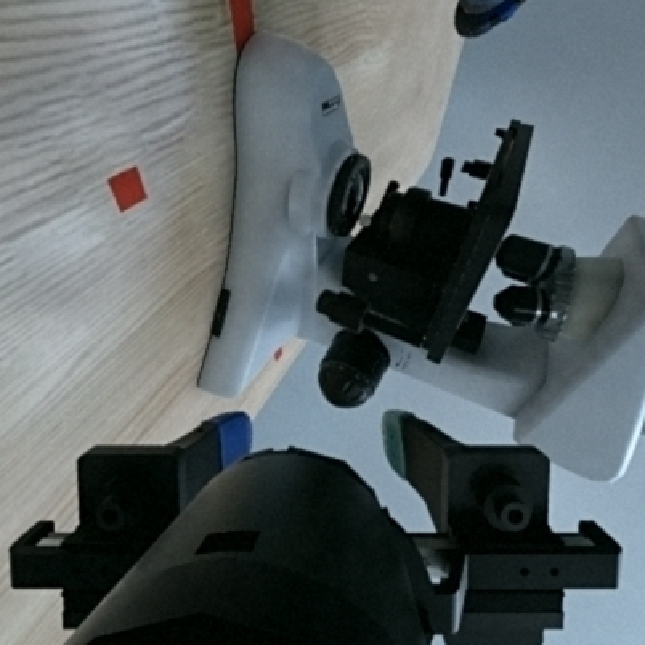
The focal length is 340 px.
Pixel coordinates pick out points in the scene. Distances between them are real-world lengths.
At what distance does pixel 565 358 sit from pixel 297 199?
0.218 metres

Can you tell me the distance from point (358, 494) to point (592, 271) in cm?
21.7

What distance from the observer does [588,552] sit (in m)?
0.099

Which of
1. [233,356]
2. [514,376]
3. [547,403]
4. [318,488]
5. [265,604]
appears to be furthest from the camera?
[233,356]

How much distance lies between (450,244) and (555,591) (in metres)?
0.173

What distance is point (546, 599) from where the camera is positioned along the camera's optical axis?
103 millimetres

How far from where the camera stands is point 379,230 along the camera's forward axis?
9.69 inches

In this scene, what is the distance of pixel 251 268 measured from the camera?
0.281 meters

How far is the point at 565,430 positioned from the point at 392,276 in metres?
0.168

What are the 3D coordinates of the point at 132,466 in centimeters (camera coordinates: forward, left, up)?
(10.4, 5.5, -3.9)

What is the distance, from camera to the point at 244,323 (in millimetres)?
300

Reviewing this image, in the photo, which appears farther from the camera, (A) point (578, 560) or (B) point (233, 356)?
(B) point (233, 356)

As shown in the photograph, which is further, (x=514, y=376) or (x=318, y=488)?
(x=514, y=376)

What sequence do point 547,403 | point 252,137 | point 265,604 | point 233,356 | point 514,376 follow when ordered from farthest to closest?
point 233,356 → point 514,376 → point 547,403 → point 252,137 → point 265,604

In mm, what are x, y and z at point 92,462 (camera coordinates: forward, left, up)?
(104, 67, -38)

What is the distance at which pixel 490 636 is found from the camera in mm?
113

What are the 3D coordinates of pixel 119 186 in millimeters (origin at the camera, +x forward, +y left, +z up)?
(175, 108, 76)

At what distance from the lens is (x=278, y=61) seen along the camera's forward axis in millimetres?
198

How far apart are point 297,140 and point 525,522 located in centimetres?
22.5

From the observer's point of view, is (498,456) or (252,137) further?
(252,137)

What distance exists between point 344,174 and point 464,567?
0.220 metres

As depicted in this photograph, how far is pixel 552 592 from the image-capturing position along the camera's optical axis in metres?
0.102

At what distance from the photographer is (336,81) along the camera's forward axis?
0.731ft
